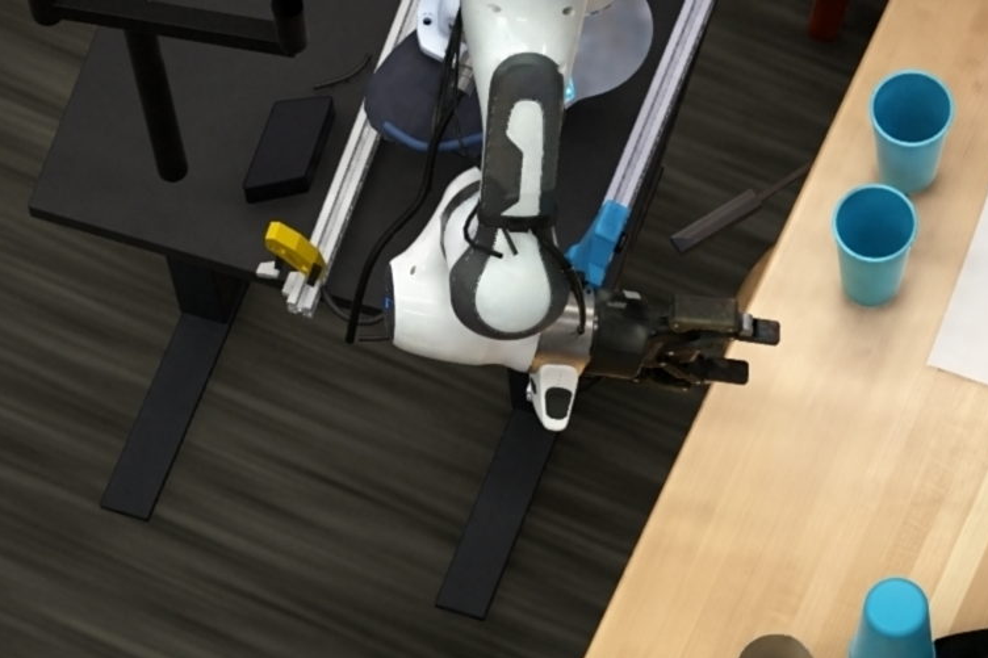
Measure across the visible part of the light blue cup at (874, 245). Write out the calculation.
Physical span ≈ 6.6 cm
Edge pixels: (836, 245), (910, 245)
Span in pixels = 910 − 836 = 74 px
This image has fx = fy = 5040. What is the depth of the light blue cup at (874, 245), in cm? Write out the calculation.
Depth = focal length × physical span / span in pixels = 5040 × 6.6 / 74 = 449.5 cm
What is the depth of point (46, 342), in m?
5.78
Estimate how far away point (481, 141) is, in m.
4.78
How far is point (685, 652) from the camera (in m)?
4.53
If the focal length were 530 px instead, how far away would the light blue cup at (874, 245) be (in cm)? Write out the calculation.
Depth = focal length × physical span / span in pixels = 530 × 6.6 / 74 = 47.3 cm
